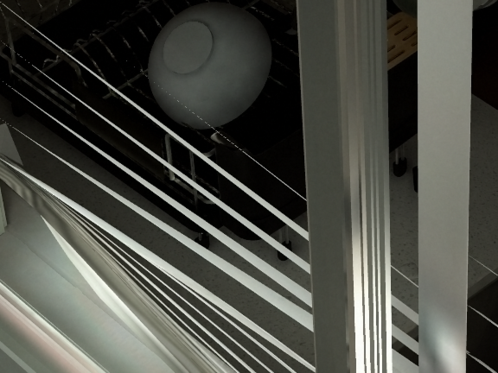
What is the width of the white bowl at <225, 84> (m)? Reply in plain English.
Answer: It measures about 0.15 m.
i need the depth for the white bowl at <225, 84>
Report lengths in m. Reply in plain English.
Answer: Somewhere near 2.56 m.
